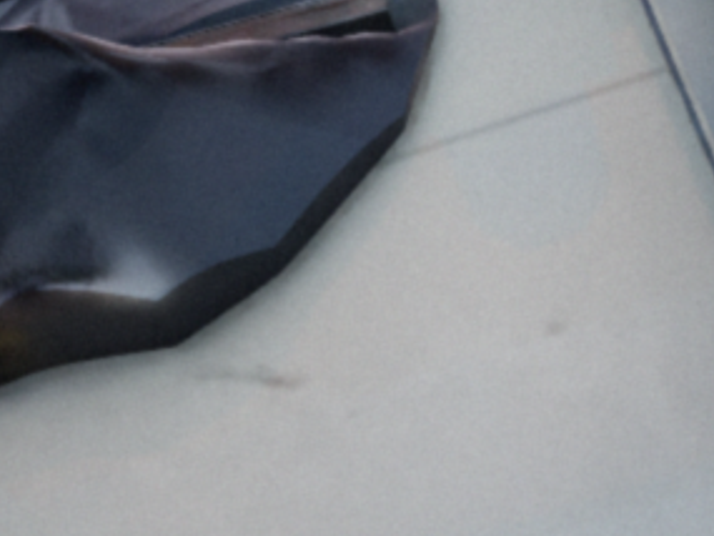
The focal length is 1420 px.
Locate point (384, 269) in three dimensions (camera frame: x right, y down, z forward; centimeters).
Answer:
(1.0, 0.1, 52.3)

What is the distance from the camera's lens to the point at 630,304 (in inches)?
18.47

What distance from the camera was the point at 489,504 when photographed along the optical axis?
43.3 centimetres

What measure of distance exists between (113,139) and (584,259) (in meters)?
0.169

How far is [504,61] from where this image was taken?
0.583 meters

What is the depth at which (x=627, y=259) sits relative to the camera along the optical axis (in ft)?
1.587

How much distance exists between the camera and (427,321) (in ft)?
1.629

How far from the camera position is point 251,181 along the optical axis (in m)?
0.531

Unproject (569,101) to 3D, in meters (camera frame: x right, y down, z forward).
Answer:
(0.082, -0.065, 0.552)

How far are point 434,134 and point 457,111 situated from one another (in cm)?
1.4

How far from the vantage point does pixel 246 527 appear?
461 millimetres

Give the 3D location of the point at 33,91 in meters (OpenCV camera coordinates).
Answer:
(-0.110, -0.060, 0.512)

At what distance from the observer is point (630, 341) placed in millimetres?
458

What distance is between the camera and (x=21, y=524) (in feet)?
1.632
